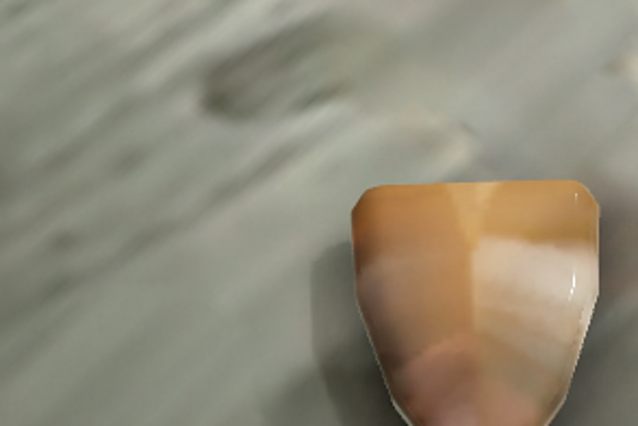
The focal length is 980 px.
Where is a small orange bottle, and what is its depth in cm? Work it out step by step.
Position in the image: (517, 259)
Edge pixels: (375, 354), (581, 347)
Size in the image = √((581 - 375)² + (354 - 347)²) = 206 px
Actual size ≈ 2.7 cm
Depth = focal length · actual size / size in the image = 980 · 2.7 / 206 = 12.8 cm
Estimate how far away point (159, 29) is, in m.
0.161
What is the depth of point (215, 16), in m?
0.162
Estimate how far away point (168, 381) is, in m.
0.141
